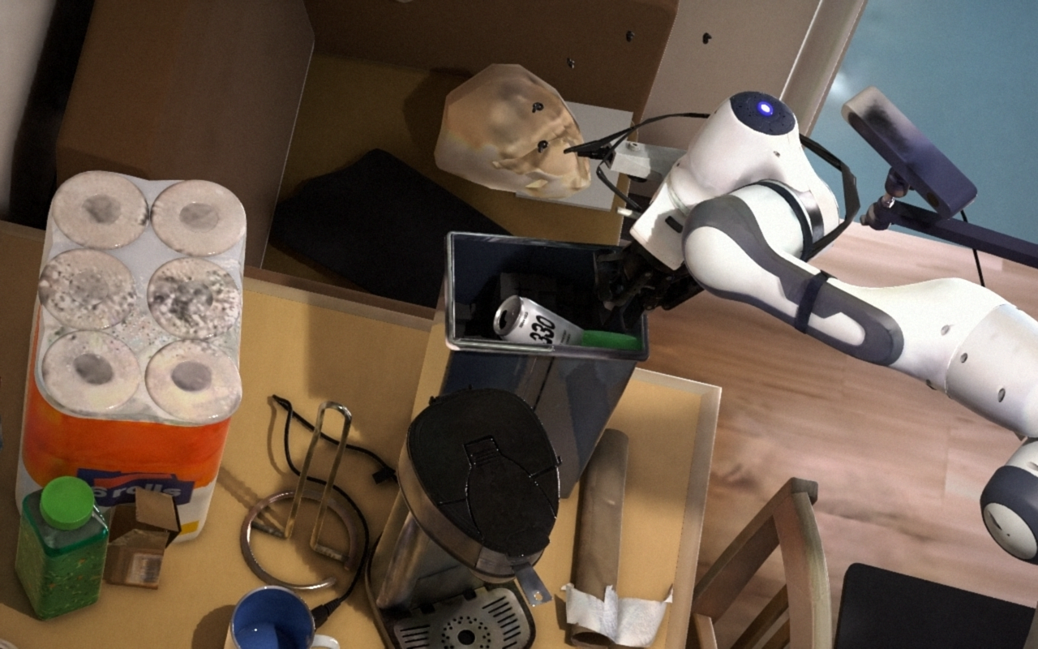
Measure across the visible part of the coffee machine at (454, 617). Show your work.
True span ~ 14.2 cm
Edge pixels: (403, 617), (526, 617)
Span in the image = 526 - 403 = 123 px
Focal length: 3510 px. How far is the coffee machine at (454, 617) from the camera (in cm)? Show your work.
Depth = focal length * true span / span in the image = 3510 * 14.2 / 123 = 405.2 cm
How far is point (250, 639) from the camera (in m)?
3.968
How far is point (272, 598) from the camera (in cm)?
392.6
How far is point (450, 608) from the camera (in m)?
4.017
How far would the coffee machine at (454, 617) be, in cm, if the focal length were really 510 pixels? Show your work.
Depth = focal length * true span / span in the image = 510 * 14.2 / 123 = 58.9 cm
